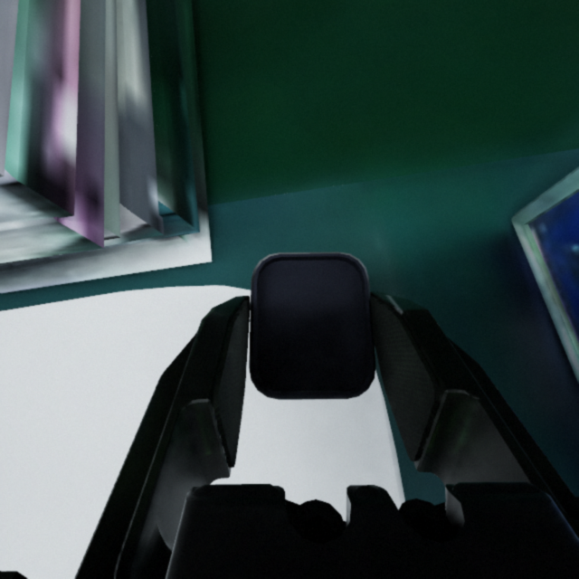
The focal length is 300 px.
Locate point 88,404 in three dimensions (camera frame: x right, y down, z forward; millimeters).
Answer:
(-111, 63, 164)

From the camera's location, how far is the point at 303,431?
0.486 feet

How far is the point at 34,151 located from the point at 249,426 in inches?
5.61

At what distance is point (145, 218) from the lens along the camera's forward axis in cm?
14.5

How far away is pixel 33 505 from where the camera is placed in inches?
6.18

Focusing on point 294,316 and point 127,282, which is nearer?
point 294,316

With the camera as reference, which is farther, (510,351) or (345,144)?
(345,144)

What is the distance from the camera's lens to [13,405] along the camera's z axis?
169mm

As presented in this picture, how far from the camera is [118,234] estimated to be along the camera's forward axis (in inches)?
5.35

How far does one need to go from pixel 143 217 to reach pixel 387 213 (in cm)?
12.8

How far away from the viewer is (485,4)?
0.611 ft

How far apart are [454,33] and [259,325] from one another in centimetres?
22.1

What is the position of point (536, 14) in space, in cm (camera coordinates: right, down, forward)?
(14.9, -16.6, 18.1)

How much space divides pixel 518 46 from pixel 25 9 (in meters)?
0.246

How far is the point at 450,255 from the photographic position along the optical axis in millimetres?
159

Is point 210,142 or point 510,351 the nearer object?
point 510,351

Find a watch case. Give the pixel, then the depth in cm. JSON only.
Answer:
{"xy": [302, 291], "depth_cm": 10.3}

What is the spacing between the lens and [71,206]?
0.107m
